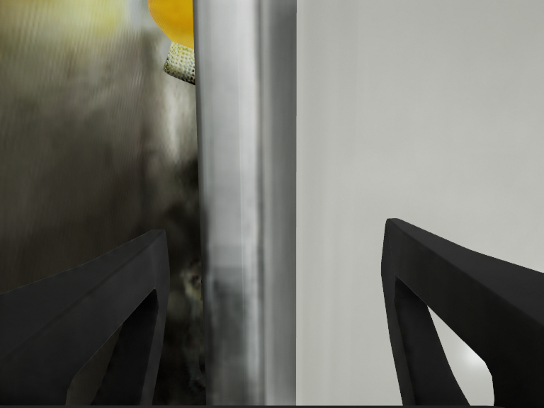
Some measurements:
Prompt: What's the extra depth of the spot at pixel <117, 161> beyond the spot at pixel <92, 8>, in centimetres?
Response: Around 4.9 cm

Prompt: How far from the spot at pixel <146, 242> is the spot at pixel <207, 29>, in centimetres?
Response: Around 4.2 cm

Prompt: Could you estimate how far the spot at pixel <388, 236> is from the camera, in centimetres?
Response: Around 12.8 cm

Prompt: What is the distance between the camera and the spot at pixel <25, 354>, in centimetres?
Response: Around 6.4 cm

